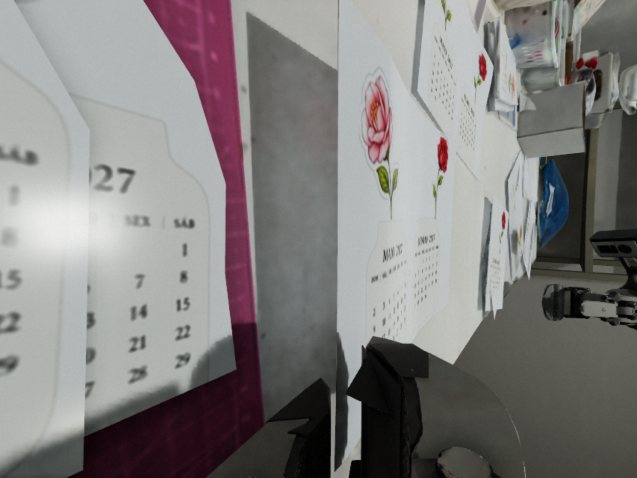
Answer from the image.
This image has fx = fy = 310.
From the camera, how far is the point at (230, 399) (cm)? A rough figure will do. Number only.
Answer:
10
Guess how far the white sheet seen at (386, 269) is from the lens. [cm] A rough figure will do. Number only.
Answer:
13
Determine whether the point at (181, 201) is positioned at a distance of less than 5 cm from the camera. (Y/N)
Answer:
N
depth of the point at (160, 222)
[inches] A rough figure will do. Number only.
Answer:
3
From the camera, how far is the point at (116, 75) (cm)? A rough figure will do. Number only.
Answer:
7
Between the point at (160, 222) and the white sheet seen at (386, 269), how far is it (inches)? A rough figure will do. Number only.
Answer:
3
